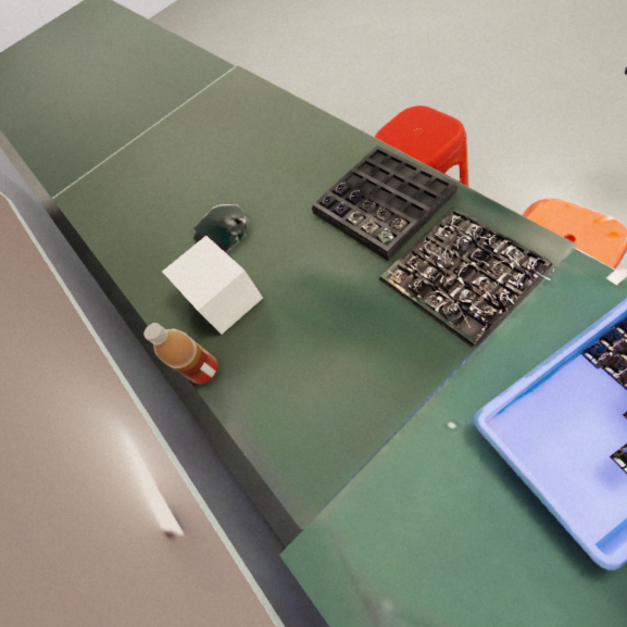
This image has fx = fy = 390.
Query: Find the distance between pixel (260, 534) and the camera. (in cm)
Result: 121.0
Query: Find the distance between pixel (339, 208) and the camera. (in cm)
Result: 92.7
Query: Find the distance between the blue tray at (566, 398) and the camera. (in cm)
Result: 65.1
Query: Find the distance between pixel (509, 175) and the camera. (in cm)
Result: 184.1
